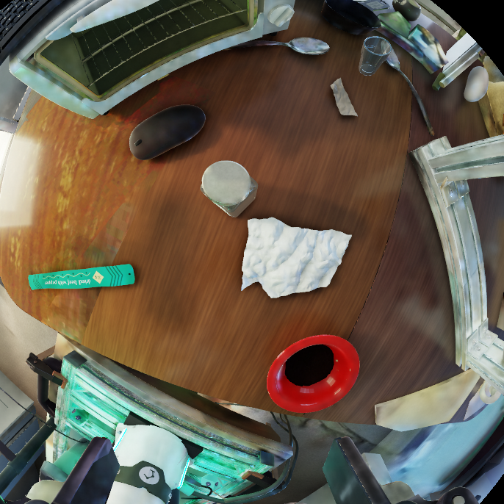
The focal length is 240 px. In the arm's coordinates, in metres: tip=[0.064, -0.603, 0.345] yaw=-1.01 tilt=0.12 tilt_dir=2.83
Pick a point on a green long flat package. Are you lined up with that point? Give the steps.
Green long flat package: pixel (48, 279)
Going straight down, the gripper lands at: (239, 285)
Error right in the image ≈ -0.349 m
Error up in the image ≈ -0.001 m
Image right, in the arm's axes = (cos(yaw), sin(yaw)) = (cos(-1.01), sin(-1.01)) = (0.532, -0.847)
Image up, in the arm's axes = (-sin(yaw), cos(yaw)) = (0.847, 0.532)
Move = error right × image right + error up × image up = -0.349 × (0.532, -0.847) + (-0.001) × (0.847, 0.532) = (-0.187, 0.295) m
Target = tip + move = (0.064, -0.603) + (-0.187, 0.295) = (-0.123, -0.308) m
Distance to move = √((-0.187)² + 0.295²) = 0.349 m
Lined up (within 0.02 m)? 0.349 ≥ 0.02, so no
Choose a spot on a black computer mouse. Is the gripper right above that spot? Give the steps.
Black computer mouse: pixel (148, 136)
Going straight down, the gripper lands at: (239, 285)
Error right in the image ≈ -0.123 m
Error up in the image ≈ 0.213 m
Image right, in the arm's axes = (cos(yaw), sin(yaw)) = (cos(-1.01), sin(-1.01)) = (0.532, -0.847)
Image up, in the arm's axes = (-sin(yaw), cos(yaw)) = (0.847, 0.532)
Move = error right × image right + error up × image up = -0.123 × (0.532, -0.847) + 0.213 × (0.847, 0.532) = (0.115, 0.217) m
Target = tip + move = (0.064, -0.603) + (0.115, 0.217) = (0.179, -0.386) m
Distance to move = √(0.115² + 0.217²) = 0.246 m
Lined up (within 0.02 m)? 0.246 ≥ 0.02, so no
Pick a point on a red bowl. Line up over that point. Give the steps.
Red bowl: pixel (304, 378)
Going straight down, the gripper lands at: (239, 285)
Error right in the image ≈ 0.114 m
Error up in the image ≈ -0.152 m
Image right, in the arm's axes = (cos(yaw), sin(yaw)) = (cos(-1.01), sin(-1.01)) = (0.532, -0.847)
Image up, in the arm's axes = (-sin(yaw), cos(yaw)) = (0.847, 0.532)
Move = error right × image right + error up × image up = 0.114 × (0.532, -0.847) + (-0.152) × (0.847, 0.532) = (-0.068, -0.177) m
Target = tip + move = (0.064, -0.603) + (-0.068, -0.177) = (-0.004, -0.780) m
Distance to move = √((-0.068)² + (-0.177)²) = 0.190 m
Lined up before moving (within 0.02 m)? 0.190 ≥ 0.02, so no
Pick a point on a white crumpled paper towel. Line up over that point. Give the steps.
White crumpled paper towel: pixel (302, 250)
Going straight down, the gripper lands at: (239, 285)
Error right in the image ≈ 0.084 m
Error up in the image ≈ 0.056 m
Image right, in the arm's axes = (cos(yaw), sin(yaw)) = (cos(-1.01), sin(-1.01)) = (0.532, -0.847)
Image up, in the arm's axes = (-sin(yaw), cos(yaw)) = (0.847, 0.532)
Move = error right × image right + error up × image up = 0.084 × (0.532, -0.847) + 0.056 × (0.847, 0.532) = (0.092, -0.041) m
Target = tip + move = (0.064, -0.603) + (0.092, -0.041) = (0.156, -0.644) m
Distance to move = √(0.092² + (-0.041)²) = 0.101 m
Lined up before moving (within 0.02 m)? 0.101 ≥ 0.02, so no
